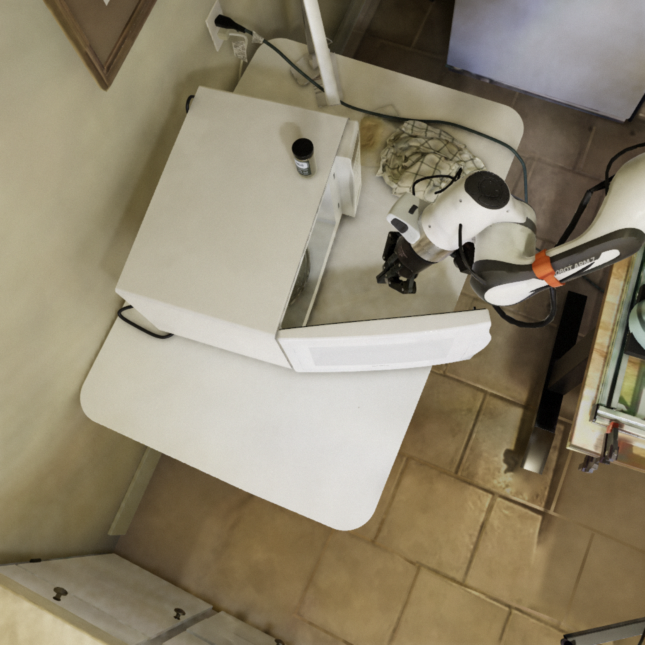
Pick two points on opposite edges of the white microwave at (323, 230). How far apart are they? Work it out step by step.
True span ≈ 56.8 cm
Endpoints: (290, 368), (350, 119)
Apparent span = √((350 - 290)² + (368 - 119)²) = 256 px
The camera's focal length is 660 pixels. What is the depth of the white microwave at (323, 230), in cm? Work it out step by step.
Distance = focal length · true span / apparent span = 660 · 56.8 / 256 = 146.4 cm
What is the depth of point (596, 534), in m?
2.134
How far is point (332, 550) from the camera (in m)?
2.188
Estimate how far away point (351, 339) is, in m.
1.304
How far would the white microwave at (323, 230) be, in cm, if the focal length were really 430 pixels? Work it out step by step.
Distance = focal length · true span / apparent span = 430 · 56.8 / 256 = 95.4 cm
